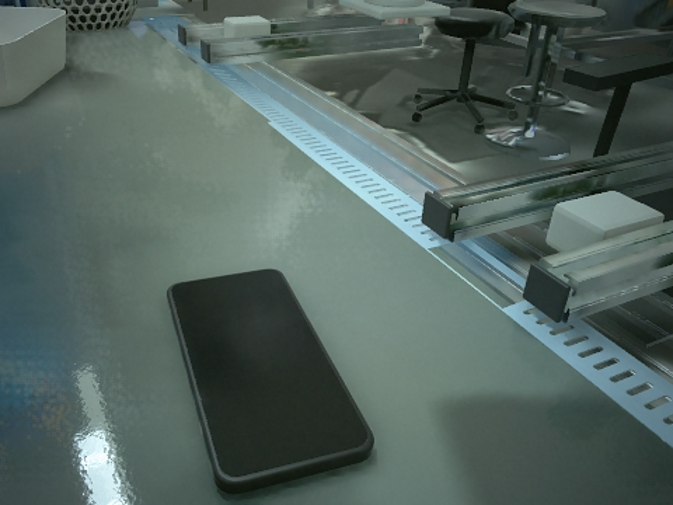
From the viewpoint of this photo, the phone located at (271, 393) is 31.0cm away.
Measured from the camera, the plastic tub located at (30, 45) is 68.7cm away.
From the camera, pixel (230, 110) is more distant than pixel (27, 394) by 39.2cm.
